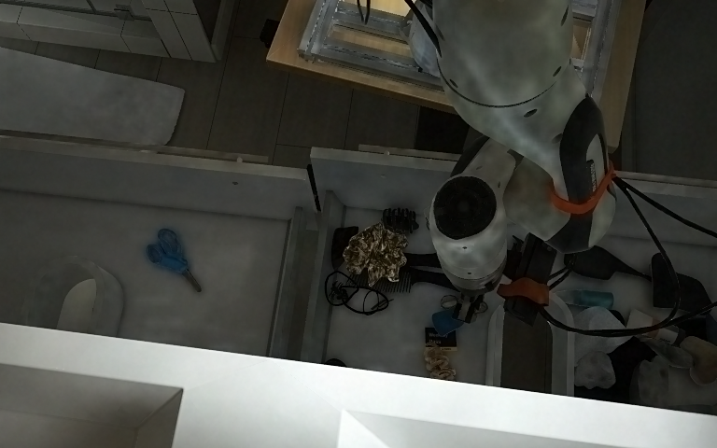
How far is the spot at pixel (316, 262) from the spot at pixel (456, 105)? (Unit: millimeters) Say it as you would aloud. Five hundred seventeen millimetres.
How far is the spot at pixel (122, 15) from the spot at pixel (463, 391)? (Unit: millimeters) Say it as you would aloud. One thousand five hundred ninety-seven millimetres.
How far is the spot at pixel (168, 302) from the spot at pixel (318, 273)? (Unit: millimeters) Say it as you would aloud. Two hundred seventy-four millimetres.
